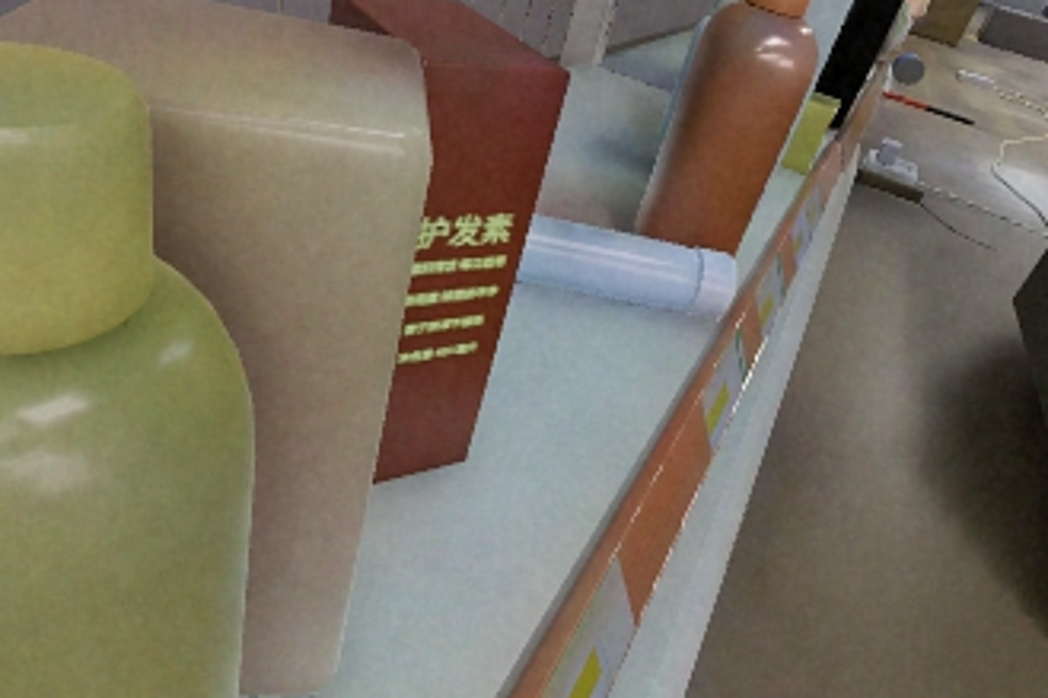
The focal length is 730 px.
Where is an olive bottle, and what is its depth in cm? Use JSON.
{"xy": [65, 626], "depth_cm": 9.3}
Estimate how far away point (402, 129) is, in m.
0.134
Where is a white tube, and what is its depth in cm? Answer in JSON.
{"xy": [632, 269], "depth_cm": 45.0}
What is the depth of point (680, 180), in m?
0.496
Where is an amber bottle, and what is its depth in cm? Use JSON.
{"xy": [740, 55], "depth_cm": 44.9}
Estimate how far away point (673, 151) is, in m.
0.502
